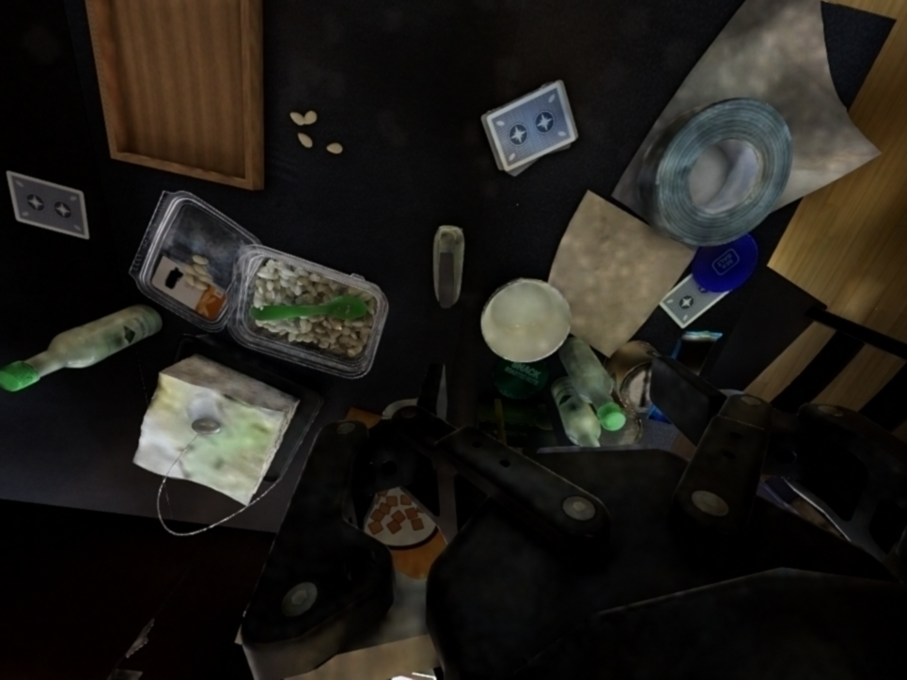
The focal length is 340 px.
Q1. What translation, sideways and vertical only, points the jaws at the blue-grey tape roll at [757, 125] in inches?
A1. right: 10.8 inches, then up: 6.2 inches

Q2. How much do the fingers need to go left or right to get in line with the brown paper sheet at [593, 267] in inches?
A2. right: 5.3 inches

Q3. The wooden tray at [252, 70] — how much sideways and how much up or down to line up in inches?
A3. left: 10.6 inches, then up: 8.4 inches

Q4. what in-plane offset gets the end effector aligned with point [618, 153] in the wrist cam view
I need it in inches.
A4. right: 5.8 inches, then up: 5.4 inches

Q5. am I lined up on point [482, 219] to within 2 inches
A5. no

Q6. lateral delta fingertips to the clear plastic container at [283, 349]
I need it in inches.
A6. left: 11.3 inches

Q7. How far in the gripper's pointing direction does the wooden tray at [252, 70] lie beyond the fingertips in inches?
A7. 11.3 inches

